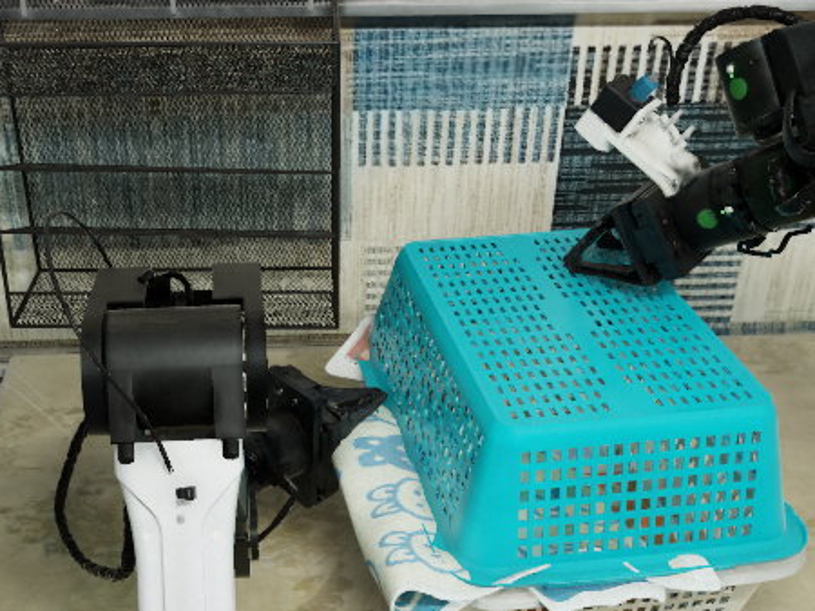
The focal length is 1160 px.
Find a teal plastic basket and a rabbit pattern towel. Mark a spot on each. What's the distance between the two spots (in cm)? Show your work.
Teal plastic basket: pixel (741, 407), depth ≈ 76.5 cm
Rabbit pattern towel: pixel (430, 586), depth ≈ 76.4 cm
Offset across the image ≈ 23.6 cm
Depth offset = 76.5 − 76.4 = 0.1 cm
Distance = √(offset across the image² + depth offset²) = √(23.6² + 0.1²) = 23.6 cm
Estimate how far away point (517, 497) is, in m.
0.76
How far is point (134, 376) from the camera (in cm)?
55.7
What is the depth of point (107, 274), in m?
0.64
